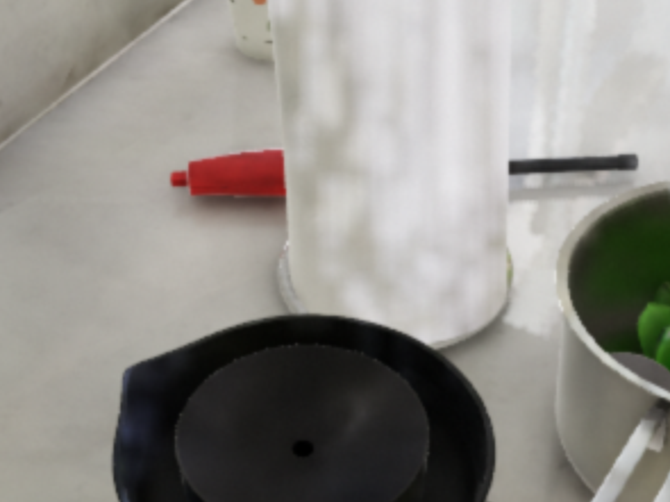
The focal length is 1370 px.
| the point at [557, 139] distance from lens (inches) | 36.0 |
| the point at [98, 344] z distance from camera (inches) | 30.4 |
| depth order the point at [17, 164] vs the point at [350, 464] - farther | point at [17, 164] |
